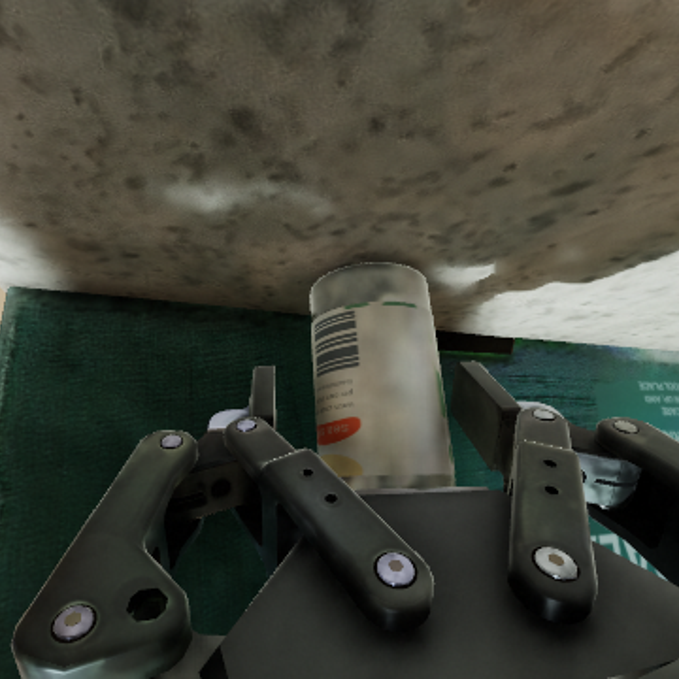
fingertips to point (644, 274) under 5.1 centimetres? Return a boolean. false
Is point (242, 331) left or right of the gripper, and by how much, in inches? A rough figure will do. Roughly 2 inches left.
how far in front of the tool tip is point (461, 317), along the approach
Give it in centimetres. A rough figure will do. About 5 centimetres.
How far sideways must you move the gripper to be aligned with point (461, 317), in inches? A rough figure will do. It's 2 inches right.
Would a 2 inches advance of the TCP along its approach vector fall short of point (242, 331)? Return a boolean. false
